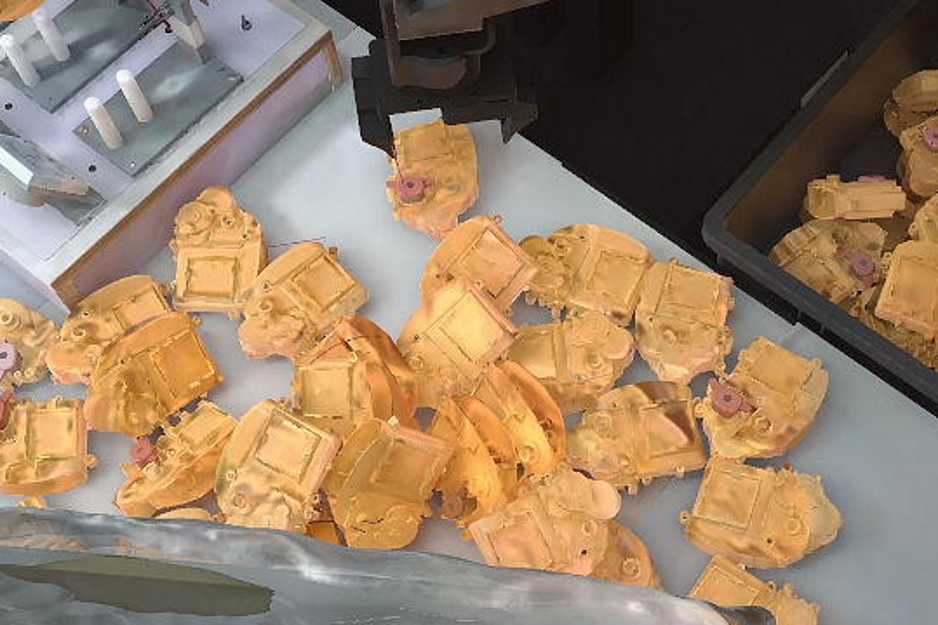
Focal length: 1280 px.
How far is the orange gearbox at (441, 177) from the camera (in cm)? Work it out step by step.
Actual span ≈ 7.7 cm
Opposite edges: (388, 180), (478, 176)
Span in the image = √((478 − 388)² + (180 − 176)²) = 90 px
Distance from the camera = focal length × actual span ÷ span in the image = 1280 × 7.7 ÷ 90 = 109.5 cm
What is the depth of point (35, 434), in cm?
96.1
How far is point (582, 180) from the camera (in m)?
1.08
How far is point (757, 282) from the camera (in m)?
1.05
